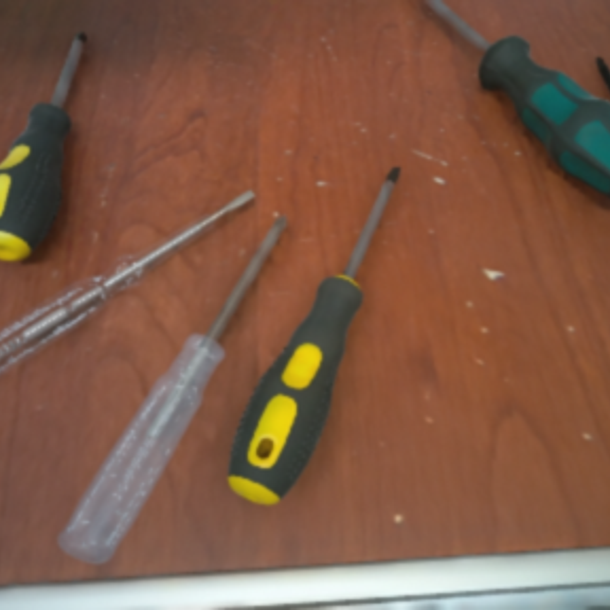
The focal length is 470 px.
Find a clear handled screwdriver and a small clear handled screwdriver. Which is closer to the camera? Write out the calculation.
Clear handled screwdriver: at (128, 460), depth ≈ 14.5 cm
Small clear handled screwdriver: at (20, 331), depth ≈ 16.7 cm
Compare the depths: 14.5 < 16.7
Answer: clear handled screwdriver
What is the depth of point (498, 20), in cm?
29.6
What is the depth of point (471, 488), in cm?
16.3
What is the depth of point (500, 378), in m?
0.18
